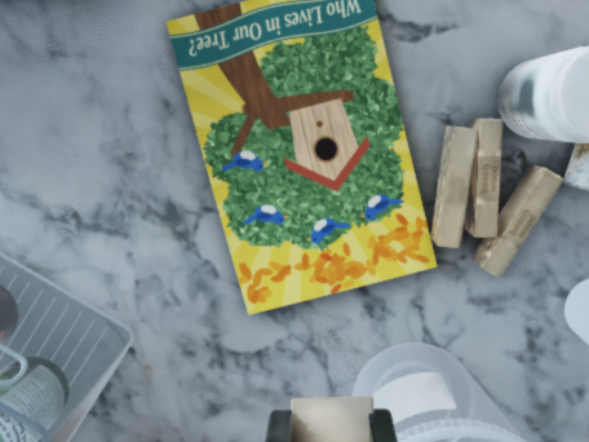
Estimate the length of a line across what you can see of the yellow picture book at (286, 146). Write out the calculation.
Actual size ≈ 12.9 cm
Edges: (206, 168), (401, 117)
Apparent size = √((401 − 206)² + (168 − 117)²) = 202 px
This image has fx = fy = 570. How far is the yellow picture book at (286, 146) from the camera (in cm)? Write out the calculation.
Distance = focal length × actual size ÷ apparent size = 570 × 12.9 ÷ 202 = 36.4 cm
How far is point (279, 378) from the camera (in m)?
0.391
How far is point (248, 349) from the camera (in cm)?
38.9
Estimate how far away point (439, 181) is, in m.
0.368
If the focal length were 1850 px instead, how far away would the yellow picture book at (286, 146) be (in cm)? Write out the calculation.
Distance = focal length × actual size ÷ apparent size = 1850 × 12.9 ÷ 202 = 118.1 cm
